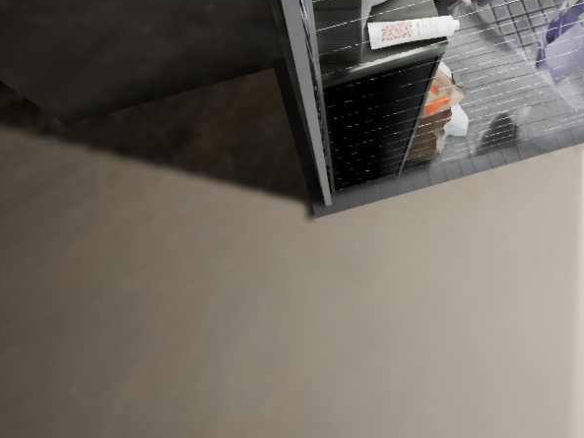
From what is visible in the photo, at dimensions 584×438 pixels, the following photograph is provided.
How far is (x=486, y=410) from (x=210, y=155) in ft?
3.650

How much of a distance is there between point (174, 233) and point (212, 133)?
0.333 metres

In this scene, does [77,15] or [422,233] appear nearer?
[77,15]

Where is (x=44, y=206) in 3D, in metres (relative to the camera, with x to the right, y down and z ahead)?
(-0.761, -0.045, 1.969)

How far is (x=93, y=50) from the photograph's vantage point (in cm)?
158.2

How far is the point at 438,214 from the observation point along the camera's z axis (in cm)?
185.2

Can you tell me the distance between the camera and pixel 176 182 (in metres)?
1.942

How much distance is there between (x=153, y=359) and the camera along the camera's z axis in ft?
6.130

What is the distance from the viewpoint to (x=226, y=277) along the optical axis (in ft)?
6.182

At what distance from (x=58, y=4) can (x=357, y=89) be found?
74.6 centimetres

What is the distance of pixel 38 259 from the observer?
1.945m

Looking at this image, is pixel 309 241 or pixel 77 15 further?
pixel 309 241

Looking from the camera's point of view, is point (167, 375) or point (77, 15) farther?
point (167, 375)

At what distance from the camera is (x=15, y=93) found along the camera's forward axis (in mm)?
2036

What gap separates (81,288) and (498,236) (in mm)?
1262

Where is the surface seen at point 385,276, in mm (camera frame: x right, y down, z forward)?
(281, 167, 1840)

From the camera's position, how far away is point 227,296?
1.875 meters

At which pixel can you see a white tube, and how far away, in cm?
[402, 37], 89.8 cm
